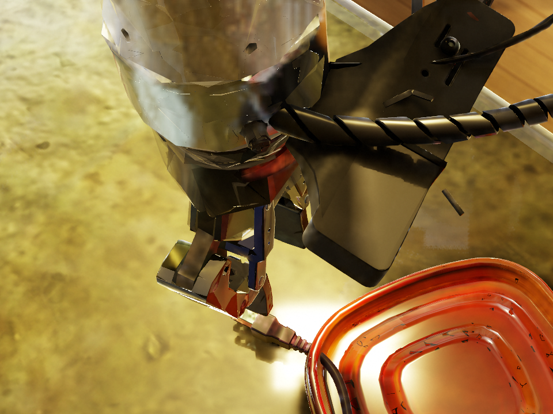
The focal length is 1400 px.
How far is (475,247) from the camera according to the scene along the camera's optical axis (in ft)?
2.746

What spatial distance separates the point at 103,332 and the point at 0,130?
0.171 metres

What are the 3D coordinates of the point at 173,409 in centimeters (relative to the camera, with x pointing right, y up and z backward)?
(-5.9, -11.6, -80.1)

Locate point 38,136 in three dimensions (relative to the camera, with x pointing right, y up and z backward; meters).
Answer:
(-0.155, 0.046, -0.913)

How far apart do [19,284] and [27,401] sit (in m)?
0.079

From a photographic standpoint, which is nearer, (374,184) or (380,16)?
(374,184)

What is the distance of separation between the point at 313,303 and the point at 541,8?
136.0cm

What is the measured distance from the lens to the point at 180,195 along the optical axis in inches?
34.56

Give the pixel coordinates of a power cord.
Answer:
(269, 330)

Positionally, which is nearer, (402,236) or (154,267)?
(402,236)

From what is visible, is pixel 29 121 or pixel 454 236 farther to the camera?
pixel 29 121

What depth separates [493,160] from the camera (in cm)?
86.8

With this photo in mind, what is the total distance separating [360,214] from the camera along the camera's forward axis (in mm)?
548

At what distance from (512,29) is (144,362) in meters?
0.329

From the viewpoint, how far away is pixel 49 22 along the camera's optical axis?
964 mm

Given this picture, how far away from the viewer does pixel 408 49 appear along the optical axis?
1.908ft

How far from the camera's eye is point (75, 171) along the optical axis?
2.937 feet

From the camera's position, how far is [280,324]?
0.803 m
